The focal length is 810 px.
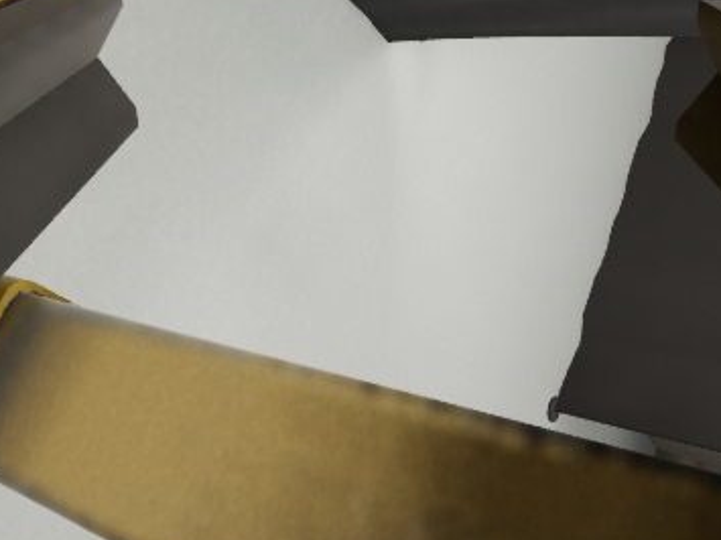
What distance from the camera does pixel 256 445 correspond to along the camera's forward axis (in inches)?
19.16

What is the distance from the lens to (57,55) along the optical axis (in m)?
0.095

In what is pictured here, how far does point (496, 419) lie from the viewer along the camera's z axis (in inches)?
16.47

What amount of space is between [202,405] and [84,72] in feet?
1.427

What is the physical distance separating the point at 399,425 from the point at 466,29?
68.61 inches

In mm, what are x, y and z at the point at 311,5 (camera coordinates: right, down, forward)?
(-117, -646, 1982)

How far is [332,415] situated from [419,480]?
72 mm

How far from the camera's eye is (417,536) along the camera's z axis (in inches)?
15.96

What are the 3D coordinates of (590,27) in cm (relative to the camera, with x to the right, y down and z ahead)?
(52.2, -55.2, 181.5)

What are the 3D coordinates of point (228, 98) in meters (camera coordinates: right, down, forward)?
(-0.291, -0.381, 1.821)

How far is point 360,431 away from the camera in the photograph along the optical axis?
1.483ft

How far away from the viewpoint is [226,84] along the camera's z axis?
1811 millimetres

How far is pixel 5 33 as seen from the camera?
0.083m

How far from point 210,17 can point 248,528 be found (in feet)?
4.871

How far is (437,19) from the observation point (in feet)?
6.636

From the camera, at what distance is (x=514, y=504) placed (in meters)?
0.386
